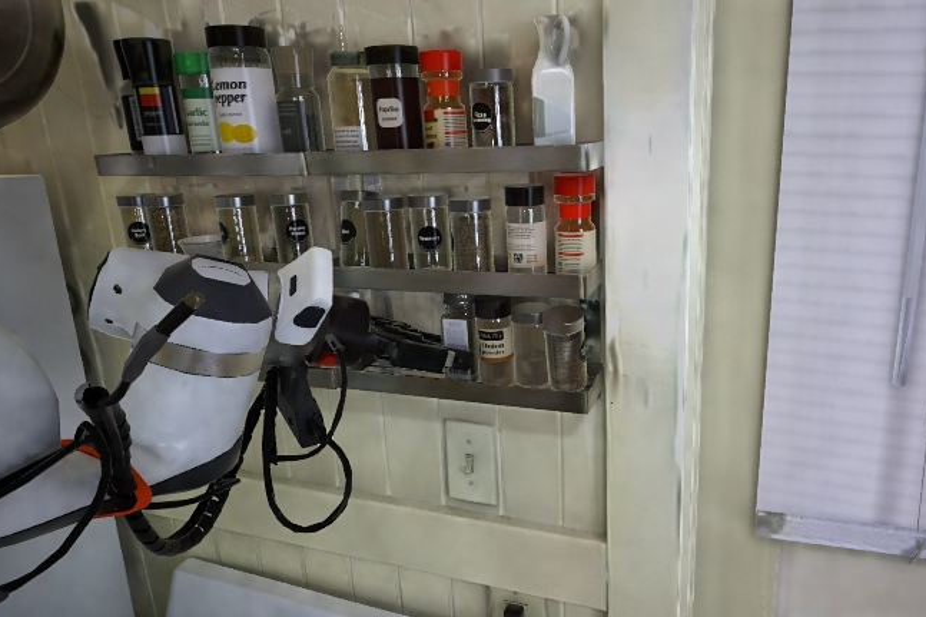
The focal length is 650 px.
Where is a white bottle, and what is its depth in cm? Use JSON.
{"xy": [547, 113], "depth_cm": 63.0}
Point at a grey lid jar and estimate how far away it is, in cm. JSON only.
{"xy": [493, 116], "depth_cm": 64.1}
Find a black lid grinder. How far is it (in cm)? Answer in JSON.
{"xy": [146, 82], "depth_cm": 74.9}
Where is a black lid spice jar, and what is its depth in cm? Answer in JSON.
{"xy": [395, 95], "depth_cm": 66.0}
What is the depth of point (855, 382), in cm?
77.0
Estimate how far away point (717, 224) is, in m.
0.785
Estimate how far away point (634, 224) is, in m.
0.674
